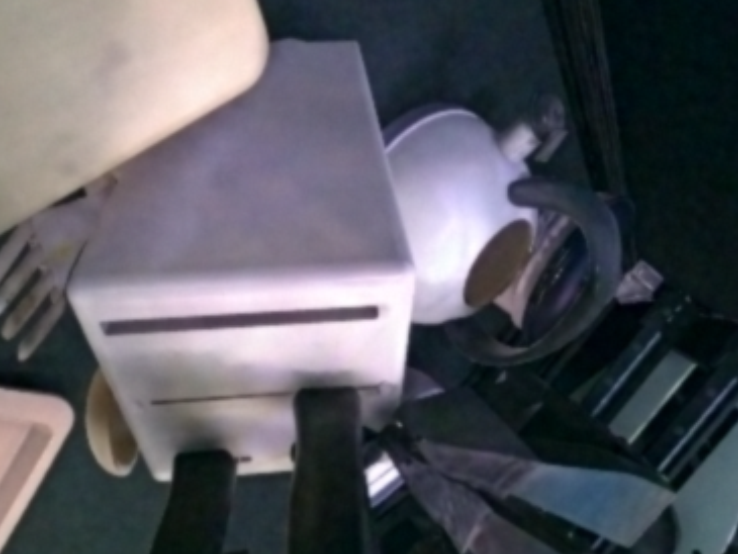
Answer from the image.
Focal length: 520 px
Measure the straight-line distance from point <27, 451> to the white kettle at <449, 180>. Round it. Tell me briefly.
Somewhere around 9 in.

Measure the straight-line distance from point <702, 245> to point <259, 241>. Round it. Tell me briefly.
Somewhere around 20 in.

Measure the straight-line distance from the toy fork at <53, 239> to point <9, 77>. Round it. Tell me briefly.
Somewhere around 2 in.

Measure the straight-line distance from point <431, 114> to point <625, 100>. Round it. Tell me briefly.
Somewhere around 8 in.

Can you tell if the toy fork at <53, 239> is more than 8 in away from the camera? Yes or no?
no

